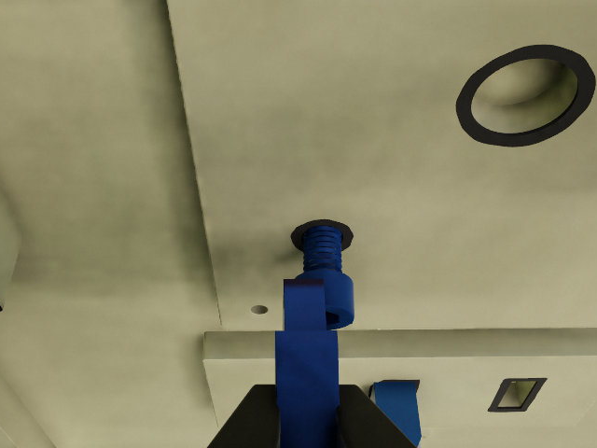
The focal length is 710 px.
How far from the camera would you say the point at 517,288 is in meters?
0.165

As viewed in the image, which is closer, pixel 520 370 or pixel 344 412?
pixel 344 412

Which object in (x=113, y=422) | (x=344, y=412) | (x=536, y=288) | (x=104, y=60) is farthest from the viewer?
(x=113, y=422)

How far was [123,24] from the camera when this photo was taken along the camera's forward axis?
0.115 m

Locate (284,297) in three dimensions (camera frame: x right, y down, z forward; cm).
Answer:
(-0.2, 1.1, 10.9)

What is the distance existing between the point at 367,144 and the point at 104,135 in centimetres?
5.1

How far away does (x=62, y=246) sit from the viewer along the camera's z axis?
0.163 m

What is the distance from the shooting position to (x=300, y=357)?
0.334 ft

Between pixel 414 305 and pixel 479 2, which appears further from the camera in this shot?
pixel 414 305

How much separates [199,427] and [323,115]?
164 millimetres

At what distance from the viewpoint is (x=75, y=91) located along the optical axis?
0.126 metres

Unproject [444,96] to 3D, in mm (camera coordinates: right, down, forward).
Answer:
(24, -21, 117)

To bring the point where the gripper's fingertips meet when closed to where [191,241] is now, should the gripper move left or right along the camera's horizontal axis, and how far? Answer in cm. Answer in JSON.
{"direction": "left", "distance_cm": 2.7}

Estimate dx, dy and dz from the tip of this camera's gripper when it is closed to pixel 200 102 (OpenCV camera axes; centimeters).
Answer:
(-1.8, -4.8, 0.6)

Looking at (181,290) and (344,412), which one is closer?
(344,412)

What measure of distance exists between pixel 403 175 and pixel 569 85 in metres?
0.032

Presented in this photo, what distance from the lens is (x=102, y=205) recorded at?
15.2cm

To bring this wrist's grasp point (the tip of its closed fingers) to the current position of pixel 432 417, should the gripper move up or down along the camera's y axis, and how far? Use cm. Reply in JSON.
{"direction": "down", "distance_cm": 3.4}

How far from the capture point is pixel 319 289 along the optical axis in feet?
0.360

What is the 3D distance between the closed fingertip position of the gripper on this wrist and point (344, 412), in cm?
1.3

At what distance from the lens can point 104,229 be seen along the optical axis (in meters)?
0.158

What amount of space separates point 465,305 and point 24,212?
104 millimetres

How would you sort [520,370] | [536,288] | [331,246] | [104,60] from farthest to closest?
[520,370] > [536,288] > [331,246] > [104,60]

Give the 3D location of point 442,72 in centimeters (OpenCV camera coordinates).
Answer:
(2.3, -2.4, 11.3)

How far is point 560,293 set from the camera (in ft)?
0.547

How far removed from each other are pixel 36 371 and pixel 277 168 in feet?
0.416
